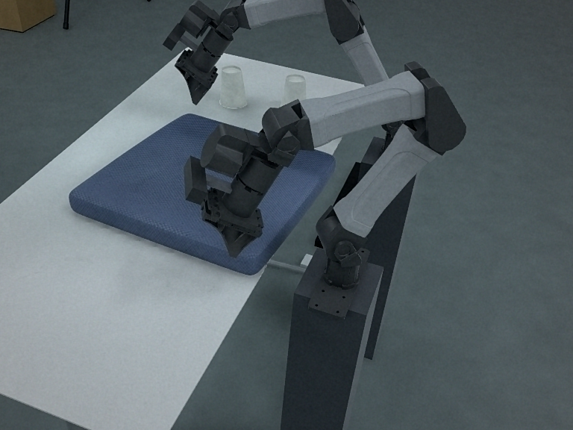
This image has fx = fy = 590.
How far into the scene is the white cup near (227, 100), counting from the camera (m)? -> 1.59 meters
Find the depth of pixel (510, 408). Measure in m. -> 1.75 meters
What distance separates pixel (176, 196) from the camera (m)? -> 1.18 meters
what is distance of pixel (192, 95) to the camera
Measure in m. -> 1.48 meters
What's the depth to pixel (352, 4) (m)? -> 1.31 meters
distance camera pixel (389, 113)
Measure in m. -> 0.89 meters
Please tell me the depth of pixel (468, 219) as seen from the camera. Measure in m. -> 2.49 meters
